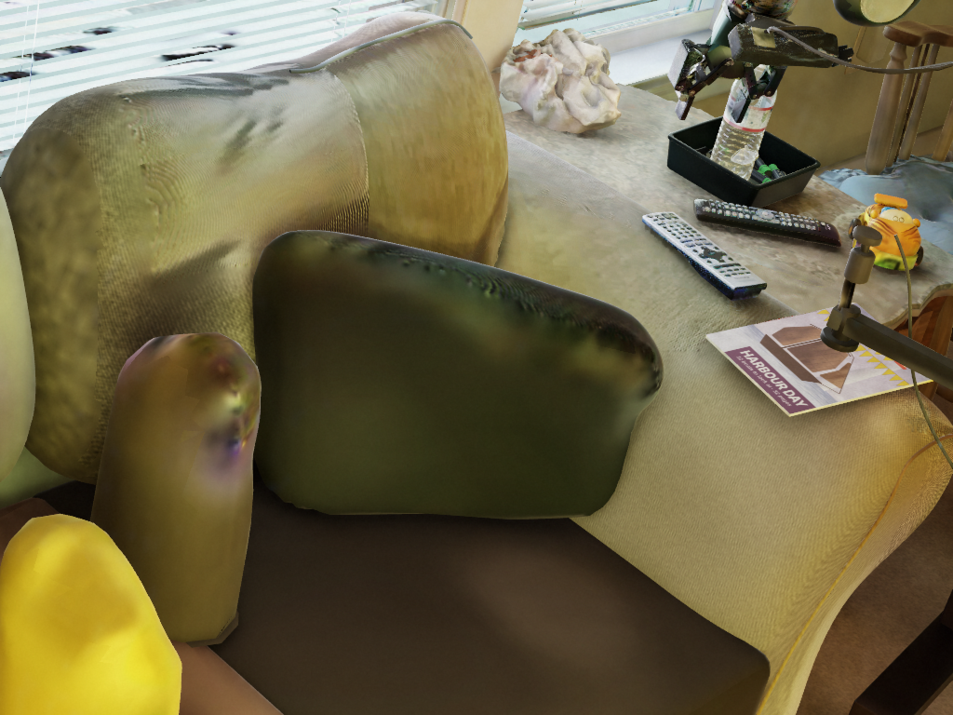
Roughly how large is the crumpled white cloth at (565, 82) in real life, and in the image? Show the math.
True size ≈ 15.3 cm
Edge pixels: (511, 101), (608, 68)
Size in pixels = √((608 − 511)² + (101 − 68)²) = 102 px
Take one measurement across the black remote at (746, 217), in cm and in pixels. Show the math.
True size ≈ 21.1 cm
Edge pixels: (693, 208), (839, 235)
Size in pixels = √((839 − 693)² + (235 − 208)²) = 148 px
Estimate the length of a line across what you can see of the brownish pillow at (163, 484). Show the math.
True size ≈ 15.9 cm
Edge pixels: (97, 476), (252, 496)
Size in pixels = √((252 − 97)² + (496 − 476)²) = 156 px
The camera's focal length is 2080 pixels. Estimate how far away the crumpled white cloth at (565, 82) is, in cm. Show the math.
Depth = focal length × true size / size in pixels = 2080 × 15.3 / 102 = 312.0 cm
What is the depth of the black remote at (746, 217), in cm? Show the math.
Depth = focal length × true size / size in pixels = 2080 × 21.1 / 148 = 296.5 cm
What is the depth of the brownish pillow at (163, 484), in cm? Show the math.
Depth = focal length × true size / size in pixels = 2080 × 15.9 / 156 = 212.0 cm
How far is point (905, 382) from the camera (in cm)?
234.1
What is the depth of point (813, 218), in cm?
298.3
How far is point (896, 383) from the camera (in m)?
2.34
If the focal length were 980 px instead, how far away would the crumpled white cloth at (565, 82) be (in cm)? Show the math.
Depth = focal length × true size / size in pixels = 980 × 15.3 / 102 = 147.0 cm
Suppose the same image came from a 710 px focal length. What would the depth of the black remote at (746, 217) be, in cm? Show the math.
Depth = focal length × true size / size in pixels = 710 × 21.1 / 148 = 101.2 cm
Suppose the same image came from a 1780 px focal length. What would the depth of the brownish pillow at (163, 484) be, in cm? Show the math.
Depth = focal length × true size / size in pixels = 1780 × 15.9 / 156 = 181.4 cm
